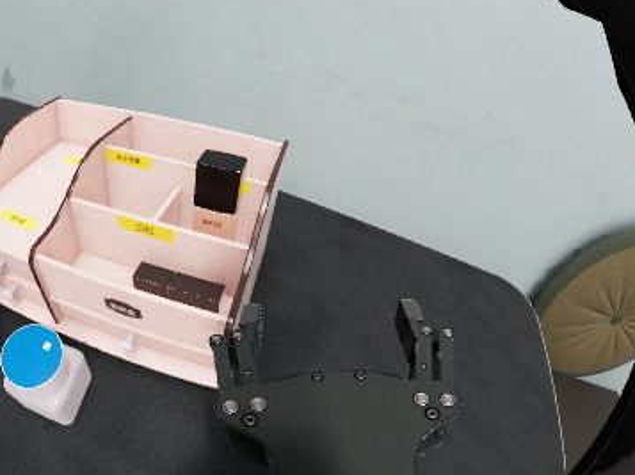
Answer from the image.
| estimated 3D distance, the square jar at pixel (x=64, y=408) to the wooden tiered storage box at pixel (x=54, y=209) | 0.170 metres |
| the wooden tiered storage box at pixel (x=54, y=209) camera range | 0.245 metres |
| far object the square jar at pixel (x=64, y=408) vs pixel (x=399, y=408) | the square jar at pixel (x=64, y=408) |
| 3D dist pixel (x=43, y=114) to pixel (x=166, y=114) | 0.243 metres |
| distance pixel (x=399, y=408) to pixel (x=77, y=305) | 0.252 metres |
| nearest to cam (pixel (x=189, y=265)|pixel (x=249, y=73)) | pixel (x=189, y=265) |
